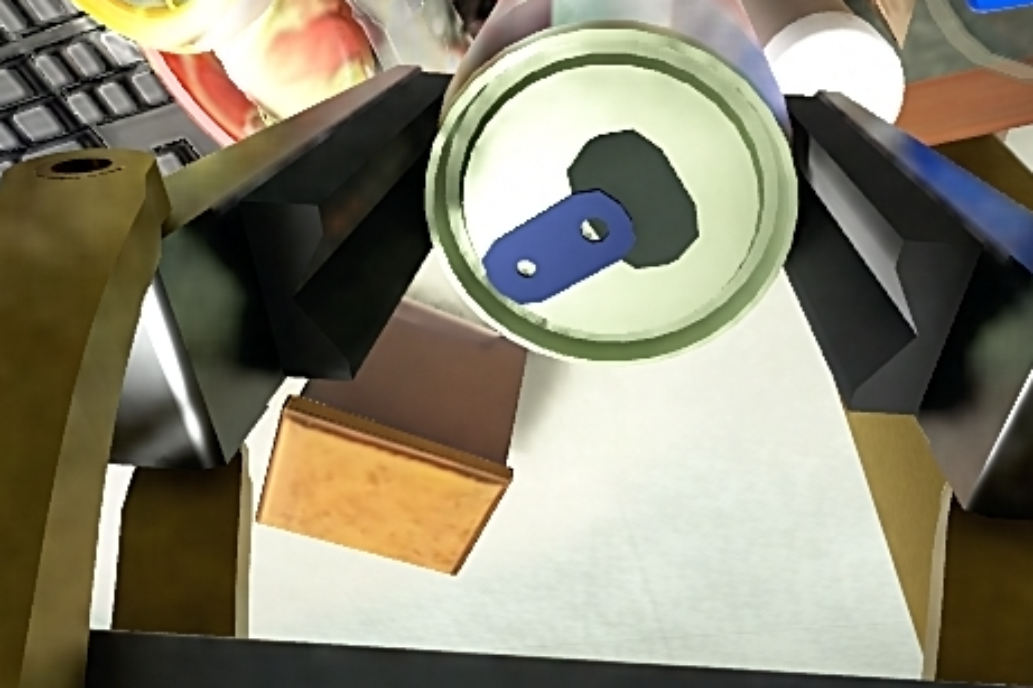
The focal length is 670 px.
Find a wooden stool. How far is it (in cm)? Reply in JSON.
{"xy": [442, 449], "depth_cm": 91.0}
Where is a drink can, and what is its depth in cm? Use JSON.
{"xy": [585, 238], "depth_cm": 10.1}
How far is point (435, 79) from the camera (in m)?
0.113
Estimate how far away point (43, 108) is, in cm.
32.4
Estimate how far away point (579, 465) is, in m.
1.382
